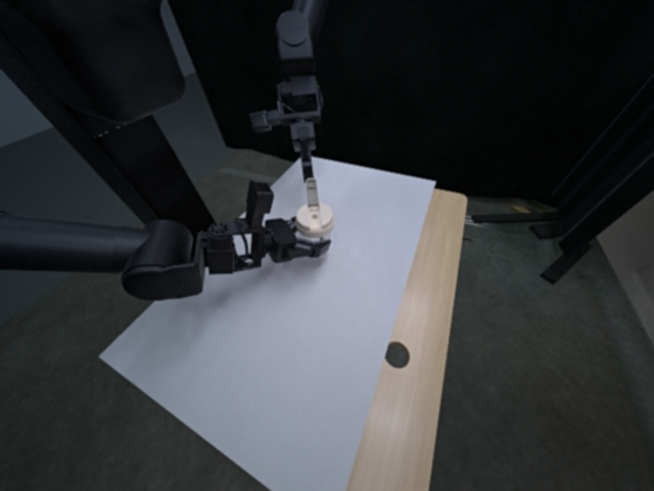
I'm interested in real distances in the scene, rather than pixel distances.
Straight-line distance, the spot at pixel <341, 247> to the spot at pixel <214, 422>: 0.42 metres.
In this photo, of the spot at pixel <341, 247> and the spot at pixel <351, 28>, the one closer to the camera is the spot at pixel <341, 247>.
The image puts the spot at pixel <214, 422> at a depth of 0.37 metres.
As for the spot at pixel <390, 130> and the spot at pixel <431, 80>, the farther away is the spot at pixel <390, 130>.
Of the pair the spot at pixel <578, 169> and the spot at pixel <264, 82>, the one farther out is the spot at pixel <264, 82>.
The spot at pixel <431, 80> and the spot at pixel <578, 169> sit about 0.91 metres from each other.
